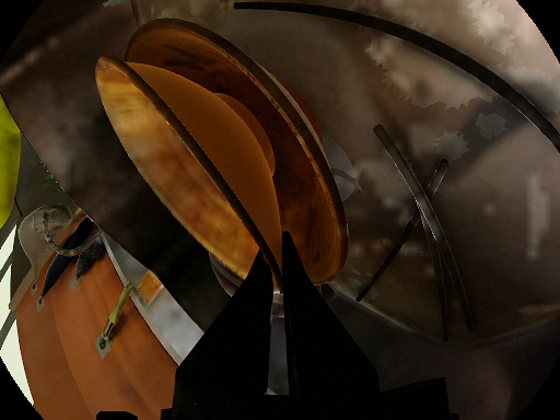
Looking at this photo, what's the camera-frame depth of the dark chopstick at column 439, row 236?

10.6 cm

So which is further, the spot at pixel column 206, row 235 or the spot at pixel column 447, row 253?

the spot at pixel column 206, row 235

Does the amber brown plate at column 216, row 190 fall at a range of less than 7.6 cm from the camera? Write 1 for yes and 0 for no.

0

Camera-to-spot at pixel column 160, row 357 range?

35.0 cm

